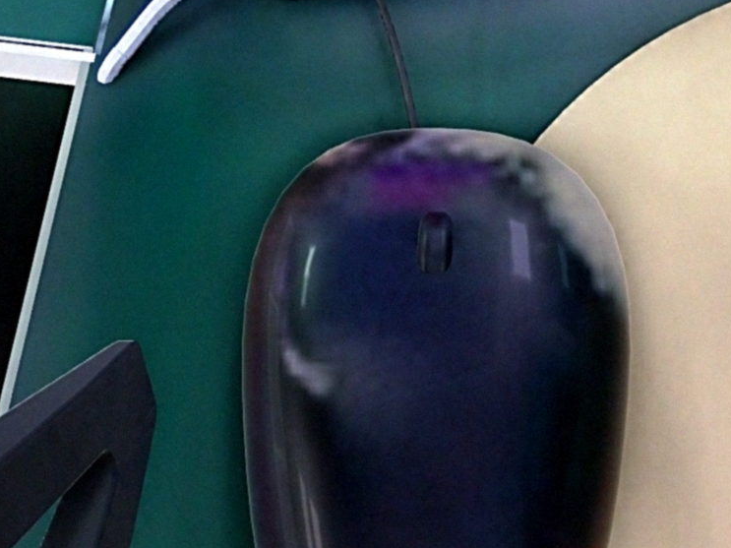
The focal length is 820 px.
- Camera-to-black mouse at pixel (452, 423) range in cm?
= 13
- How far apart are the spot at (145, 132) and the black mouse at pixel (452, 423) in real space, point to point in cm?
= 9
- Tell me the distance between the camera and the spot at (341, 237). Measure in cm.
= 14
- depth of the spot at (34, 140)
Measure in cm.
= 96
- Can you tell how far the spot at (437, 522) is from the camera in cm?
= 13
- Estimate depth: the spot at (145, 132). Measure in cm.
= 17
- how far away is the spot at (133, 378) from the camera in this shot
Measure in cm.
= 12
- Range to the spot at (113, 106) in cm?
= 18
